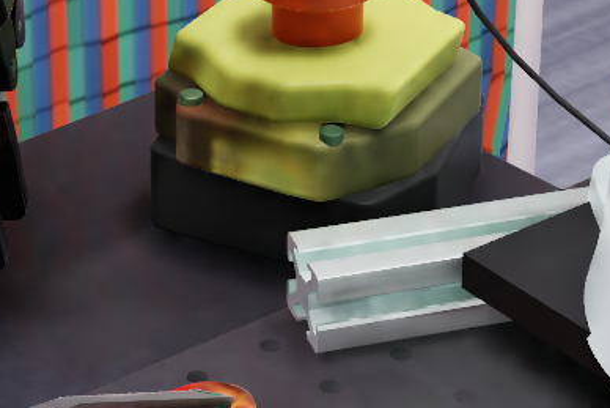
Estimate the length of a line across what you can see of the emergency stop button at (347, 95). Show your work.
Physical size ≈ 10.3 cm
Endpoints: (154, 95), (483, 95)
Size in the image = 483 - 154 = 329 px
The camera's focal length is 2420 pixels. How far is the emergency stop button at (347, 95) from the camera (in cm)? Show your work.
Depth = focal length * physical size / size in the image = 2420 * 10.3 / 329 = 75.8 cm
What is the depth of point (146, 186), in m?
0.779
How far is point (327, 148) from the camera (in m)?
0.705
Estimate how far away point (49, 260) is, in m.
0.738
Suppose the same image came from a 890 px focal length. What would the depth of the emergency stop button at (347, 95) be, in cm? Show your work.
Depth = focal length * physical size / size in the image = 890 * 10.3 / 329 = 27.9 cm
